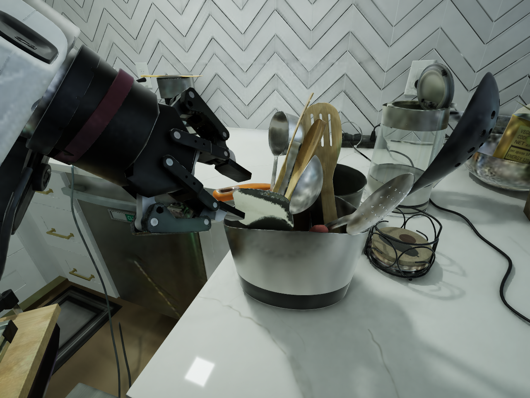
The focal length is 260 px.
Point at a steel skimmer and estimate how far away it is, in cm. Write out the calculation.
Pixel: (358, 226)
Edge pixels: (346, 226), (414, 180)
Apparent span = √((414 - 346)² + (226 - 180)²) = 82 px
Real span ≈ 8.5 cm
Depth = focal length · real span / apparent span = 260 · 8.5 / 82 = 27.0 cm
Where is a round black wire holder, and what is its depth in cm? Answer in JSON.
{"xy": [428, 269], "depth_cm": 44.4}
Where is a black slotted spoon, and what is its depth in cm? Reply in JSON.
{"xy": [470, 139], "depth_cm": 22.4}
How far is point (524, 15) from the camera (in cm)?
82.1
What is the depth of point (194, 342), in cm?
36.4
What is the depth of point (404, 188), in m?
0.251
